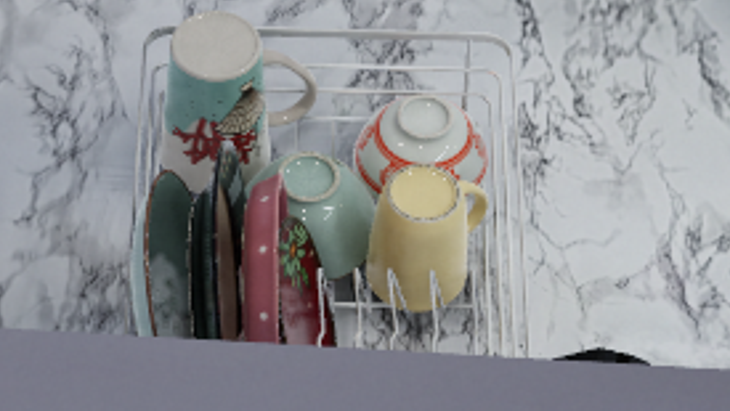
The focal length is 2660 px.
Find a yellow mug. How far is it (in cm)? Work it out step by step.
Location: (434, 210)
Opposite edges: (371, 223), (467, 252)
Span in the image = sqrt((467 - 371)^2 + (252 - 223)^2) = 100 px
True span: about 8.2 cm
Distance from the camera = focal length * true span / span in the image = 2660 * 8.2 / 100 = 218.1 cm
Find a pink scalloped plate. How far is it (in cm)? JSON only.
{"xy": [256, 285], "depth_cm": 195.9}
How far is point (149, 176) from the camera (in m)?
2.252
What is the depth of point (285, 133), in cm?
229.4
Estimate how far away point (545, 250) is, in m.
2.229
